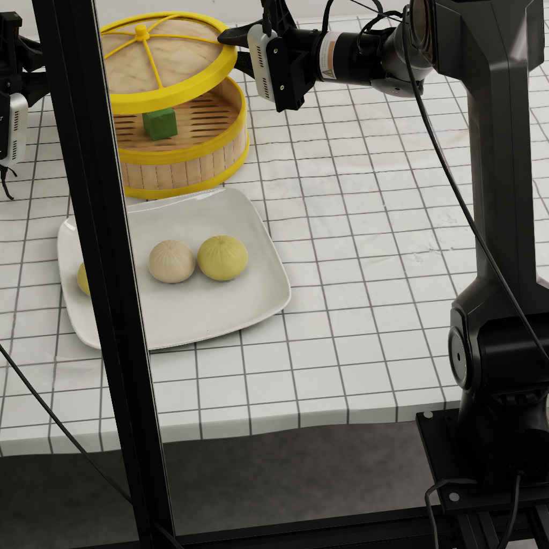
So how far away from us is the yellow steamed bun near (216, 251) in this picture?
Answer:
103.4 centimeters
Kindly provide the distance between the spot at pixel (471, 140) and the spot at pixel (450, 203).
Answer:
37.5 centimeters
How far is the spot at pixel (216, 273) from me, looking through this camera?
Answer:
103.5 centimeters
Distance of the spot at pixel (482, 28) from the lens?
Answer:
75.0 centimeters
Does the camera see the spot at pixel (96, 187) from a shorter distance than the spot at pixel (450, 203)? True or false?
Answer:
True
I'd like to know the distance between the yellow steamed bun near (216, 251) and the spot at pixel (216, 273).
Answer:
2.3 centimeters
